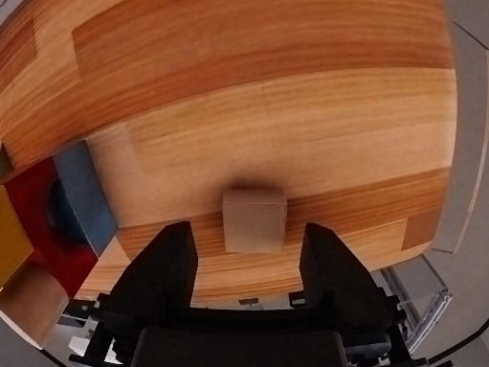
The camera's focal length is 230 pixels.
> What left-right shift would put the TCP in line with pixel (436,71)? Roughly is fine. Spell it out.
Right by ten centimetres
> Is the closest approach of the TCP's axis to pixel (104,129) within 5 centimetres?
No
> What forward distance along the approach axis separates the fingertips from pixel (104,129)? Roughly is fine. Spell it out.
Three centimetres
> Give me the in-plane correction for aiming the gripper at pixel (257,261). Roughly is fine. Spell it out.
Right by one centimetre; down by four centimetres
